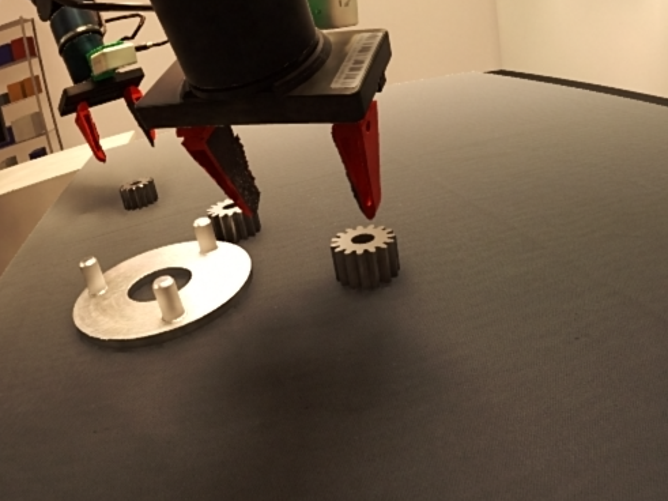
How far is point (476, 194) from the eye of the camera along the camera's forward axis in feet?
1.402

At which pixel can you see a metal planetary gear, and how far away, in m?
(359, 267), 0.308 m

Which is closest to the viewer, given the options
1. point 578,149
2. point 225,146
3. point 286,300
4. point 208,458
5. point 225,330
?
point 208,458

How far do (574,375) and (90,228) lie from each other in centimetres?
49.7

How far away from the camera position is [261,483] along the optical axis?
19.0cm

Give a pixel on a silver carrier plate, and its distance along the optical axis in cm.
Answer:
[104,313], 32.3 cm

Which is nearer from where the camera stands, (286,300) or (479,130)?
(286,300)

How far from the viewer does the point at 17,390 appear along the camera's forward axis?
26.6 cm

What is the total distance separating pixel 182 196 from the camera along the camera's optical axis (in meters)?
0.562

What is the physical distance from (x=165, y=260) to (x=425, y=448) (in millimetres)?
267

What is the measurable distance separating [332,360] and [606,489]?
5.81 inches

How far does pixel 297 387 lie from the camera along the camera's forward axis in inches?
9.55

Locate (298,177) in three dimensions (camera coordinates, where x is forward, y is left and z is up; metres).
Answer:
(0.552, 0.039, 0.080)

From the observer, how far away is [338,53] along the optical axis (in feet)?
0.625

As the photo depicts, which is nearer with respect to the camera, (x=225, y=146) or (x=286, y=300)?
(x=225, y=146)

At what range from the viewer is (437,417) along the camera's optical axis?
208 millimetres

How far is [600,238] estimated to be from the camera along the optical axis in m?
0.318

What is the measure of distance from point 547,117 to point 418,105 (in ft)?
0.817

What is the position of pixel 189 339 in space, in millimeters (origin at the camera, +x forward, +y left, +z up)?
(295, 87, -54)
